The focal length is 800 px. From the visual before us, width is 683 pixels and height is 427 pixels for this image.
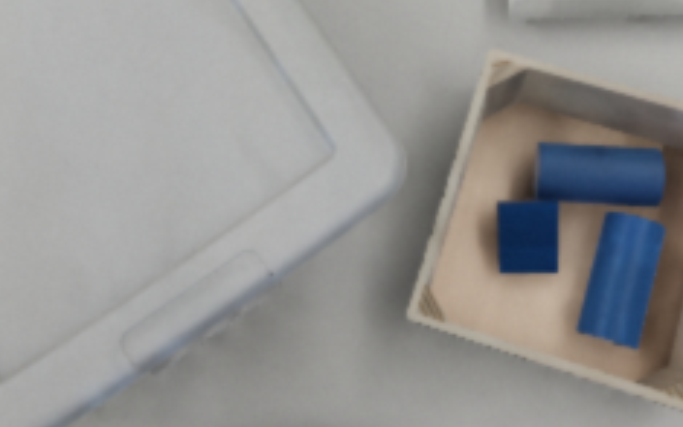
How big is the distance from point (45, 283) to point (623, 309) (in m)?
0.25

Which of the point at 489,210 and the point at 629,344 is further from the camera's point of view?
the point at 489,210

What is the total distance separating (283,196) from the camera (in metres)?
0.32

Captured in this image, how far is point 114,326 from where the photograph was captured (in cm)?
31.7

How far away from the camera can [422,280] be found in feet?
1.18

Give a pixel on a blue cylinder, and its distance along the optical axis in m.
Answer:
[623,312], 0.373 m

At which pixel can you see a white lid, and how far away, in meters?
(13, 181), 0.333 meters

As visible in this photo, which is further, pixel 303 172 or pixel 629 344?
pixel 629 344

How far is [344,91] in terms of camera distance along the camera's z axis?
1.043ft

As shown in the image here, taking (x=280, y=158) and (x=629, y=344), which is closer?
(x=280, y=158)

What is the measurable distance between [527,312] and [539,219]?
5.0 cm

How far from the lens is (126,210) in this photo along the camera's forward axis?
32.6 cm

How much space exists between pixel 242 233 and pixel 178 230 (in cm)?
2.7

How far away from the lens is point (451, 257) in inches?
16.40

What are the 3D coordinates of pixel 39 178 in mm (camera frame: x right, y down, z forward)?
(-122, -15, 332)

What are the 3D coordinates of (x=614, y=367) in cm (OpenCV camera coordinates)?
(13.5, 7.5, 39.9)

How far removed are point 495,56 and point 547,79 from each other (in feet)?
0.09

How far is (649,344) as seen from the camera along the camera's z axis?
398mm

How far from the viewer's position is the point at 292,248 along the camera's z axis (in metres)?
0.31
